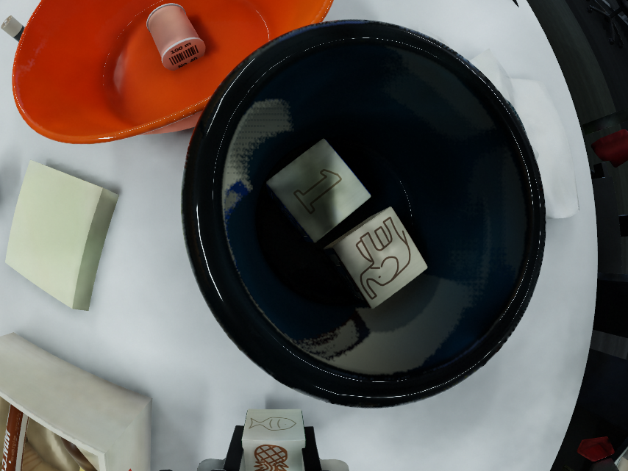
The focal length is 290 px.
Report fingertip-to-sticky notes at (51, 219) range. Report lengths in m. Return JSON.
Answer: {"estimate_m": 0.184}
